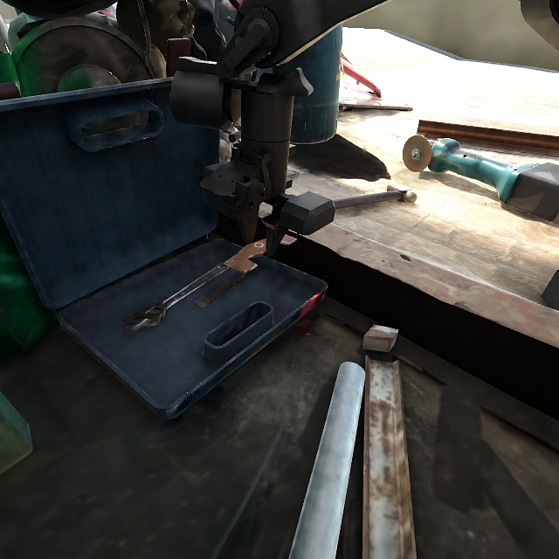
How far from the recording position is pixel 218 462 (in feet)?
1.095

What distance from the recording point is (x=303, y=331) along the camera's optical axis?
18.80 inches

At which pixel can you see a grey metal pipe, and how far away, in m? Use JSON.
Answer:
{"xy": [327, 495], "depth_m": 0.266}

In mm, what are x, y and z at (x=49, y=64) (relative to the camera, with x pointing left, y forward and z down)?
(284, 413, -265)

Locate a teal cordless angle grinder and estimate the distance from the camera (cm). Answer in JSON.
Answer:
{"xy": [520, 183], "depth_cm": 69.5}

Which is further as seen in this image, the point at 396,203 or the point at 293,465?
the point at 396,203

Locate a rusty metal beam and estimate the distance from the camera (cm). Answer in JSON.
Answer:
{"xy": [382, 443], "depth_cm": 34.7}

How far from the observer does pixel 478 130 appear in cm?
110.2

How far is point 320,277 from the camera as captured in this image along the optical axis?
53.3 cm

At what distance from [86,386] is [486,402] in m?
0.475

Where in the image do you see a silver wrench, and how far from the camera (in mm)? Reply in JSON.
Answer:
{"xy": [138, 320], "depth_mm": 471}

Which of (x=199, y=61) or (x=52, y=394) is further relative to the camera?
(x=52, y=394)

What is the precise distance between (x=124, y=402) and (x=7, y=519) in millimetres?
130

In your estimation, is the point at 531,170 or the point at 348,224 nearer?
the point at 348,224

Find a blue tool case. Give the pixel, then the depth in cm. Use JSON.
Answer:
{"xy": [89, 240], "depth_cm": 46.5}

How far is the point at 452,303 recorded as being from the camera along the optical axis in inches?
15.81

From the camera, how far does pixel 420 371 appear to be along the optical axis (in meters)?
0.427

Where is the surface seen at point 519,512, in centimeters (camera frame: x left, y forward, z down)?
(-21.7, 30.3, 21.1)

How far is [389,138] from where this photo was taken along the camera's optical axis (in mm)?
1151

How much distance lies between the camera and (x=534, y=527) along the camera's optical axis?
0.964 ft

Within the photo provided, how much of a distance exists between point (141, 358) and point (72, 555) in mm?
195

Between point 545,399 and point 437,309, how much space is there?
5.71 inches
